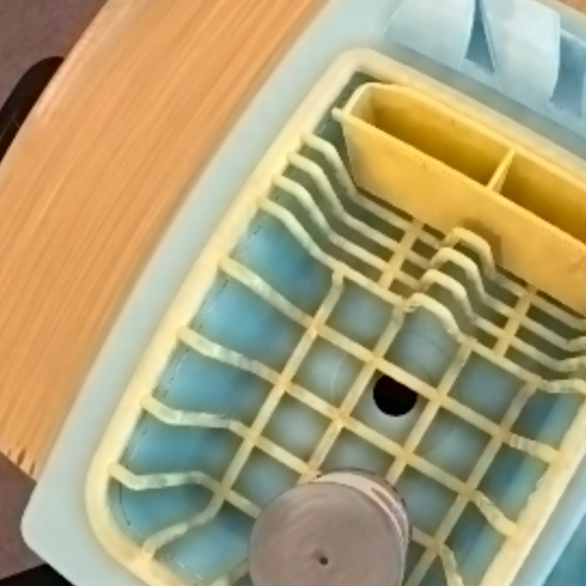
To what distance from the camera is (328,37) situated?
0.722 ft

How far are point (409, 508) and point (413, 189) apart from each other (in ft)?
0.39

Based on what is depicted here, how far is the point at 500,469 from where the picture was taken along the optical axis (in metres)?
0.23

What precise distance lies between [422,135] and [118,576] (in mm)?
181

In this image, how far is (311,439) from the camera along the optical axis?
9.81 inches

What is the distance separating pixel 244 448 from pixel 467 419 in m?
0.09

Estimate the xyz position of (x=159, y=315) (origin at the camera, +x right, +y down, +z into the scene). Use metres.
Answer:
(-0.044, 0.007, 0.214)

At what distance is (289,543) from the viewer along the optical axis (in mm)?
178

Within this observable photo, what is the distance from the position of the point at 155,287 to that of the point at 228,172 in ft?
0.15

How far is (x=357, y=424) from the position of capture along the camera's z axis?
0.24 meters

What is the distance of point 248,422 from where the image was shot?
25.6 cm

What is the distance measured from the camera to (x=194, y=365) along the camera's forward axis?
0.22 m

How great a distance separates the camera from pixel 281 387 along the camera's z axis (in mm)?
247

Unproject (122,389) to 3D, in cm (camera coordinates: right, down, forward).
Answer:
(-5.7, 3.1, 21.3)
